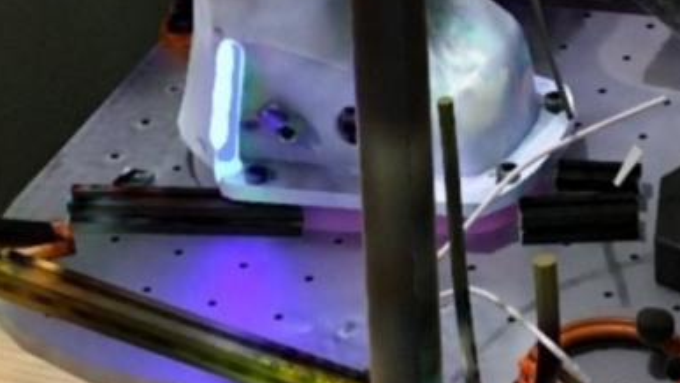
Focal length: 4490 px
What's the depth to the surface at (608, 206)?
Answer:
2.46 m
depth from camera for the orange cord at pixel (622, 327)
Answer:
2.37 m
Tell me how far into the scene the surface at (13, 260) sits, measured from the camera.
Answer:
2.44 m
